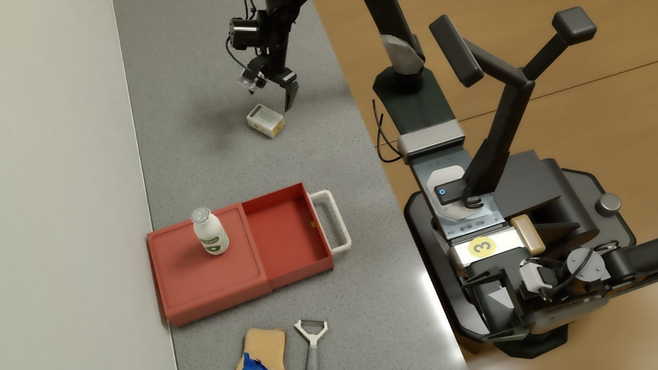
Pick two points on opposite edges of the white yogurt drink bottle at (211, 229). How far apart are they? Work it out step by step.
True size ≈ 5.0 cm
Opposite edges: (198, 237), (221, 224)
Size in pixels = √((221 − 198)² + (237 − 224)²) = 26 px
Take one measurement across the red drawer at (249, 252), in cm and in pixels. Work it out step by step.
True size ≈ 20.4 cm
Opposite edges: (232, 204), (264, 294)
Size in pixels = √((264 − 232)² + (294 − 204)²) = 96 px
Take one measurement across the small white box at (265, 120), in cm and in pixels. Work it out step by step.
True size ≈ 8.4 cm
Opposite edges: (250, 112), (280, 128)
Size in pixels = √((280 − 250)² + (128 − 112)²) = 34 px
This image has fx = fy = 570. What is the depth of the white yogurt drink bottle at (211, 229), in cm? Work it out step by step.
Depth = focal length × true size ÷ size in pixels = 570 × 5.0 ÷ 26 = 109.6 cm
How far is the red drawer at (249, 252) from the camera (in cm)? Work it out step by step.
Depth = focal length × true size ÷ size in pixels = 570 × 20.4 ÷ 96 = 121.1 cm
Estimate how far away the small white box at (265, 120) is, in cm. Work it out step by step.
Depth = focal length × true size ÷ size in pixels = 570 × 8.4 ÷ 34 = 140.8 cm
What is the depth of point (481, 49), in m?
0.922
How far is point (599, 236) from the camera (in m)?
1.744
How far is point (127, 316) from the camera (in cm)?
92.1
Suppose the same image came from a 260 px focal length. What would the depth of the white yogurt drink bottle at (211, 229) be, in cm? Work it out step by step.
Depth = focal length × true size ÷ size in pixels = 260 × 5.0 ÷ 26 = 50.0 cm
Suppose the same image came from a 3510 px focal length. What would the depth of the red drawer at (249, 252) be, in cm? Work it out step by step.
Depth = focal length × true size ÷ size in pixels = 3510 × 20.4 ÷ 96 = 745.9 cm
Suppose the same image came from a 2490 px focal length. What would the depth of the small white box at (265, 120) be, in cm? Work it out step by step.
Depth = focal length × true size ÷ size in pixels = 2490 × 8.4 ÷ 34 = 615.2 cm
